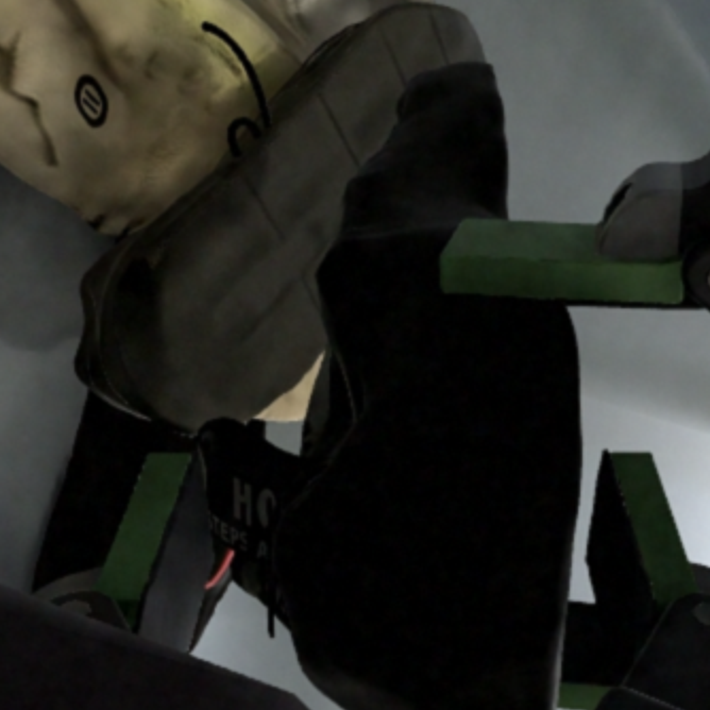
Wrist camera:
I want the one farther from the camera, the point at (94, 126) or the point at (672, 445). the point at (672, 445)
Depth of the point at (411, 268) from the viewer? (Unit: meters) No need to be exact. ~0.19 metres
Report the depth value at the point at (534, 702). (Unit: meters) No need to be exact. ~0.16 metres
